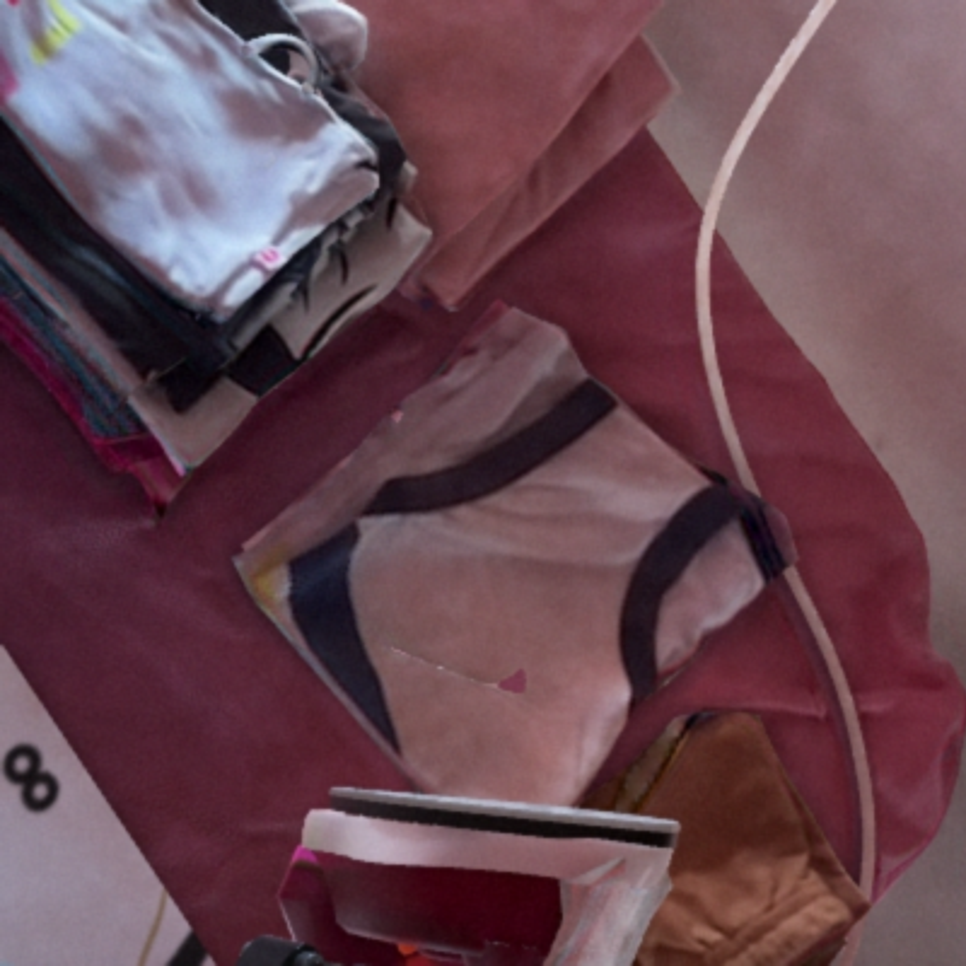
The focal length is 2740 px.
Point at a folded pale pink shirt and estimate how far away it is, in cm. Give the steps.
Position in the image: (621, 534)
Endpoints: (365, 441), (649, 697)
Span in pixels = sqrt((649 - 365)^2 + (697 - 441)^2) = 382 px
Actual span: about 17.9 cm
Depth = focal length * actual span / span in pixels = 2740 * 17.9 / 382 = 128.4 cm
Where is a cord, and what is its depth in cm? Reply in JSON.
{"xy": [795, 51], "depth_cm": 120.6}
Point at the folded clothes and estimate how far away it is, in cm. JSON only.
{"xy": [138, 346], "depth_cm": 112.4}
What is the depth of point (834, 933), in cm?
128.0
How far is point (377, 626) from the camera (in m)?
1.229
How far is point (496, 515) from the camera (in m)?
1.276
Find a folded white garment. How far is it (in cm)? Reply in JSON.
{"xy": [129, 129], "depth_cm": 113.3}
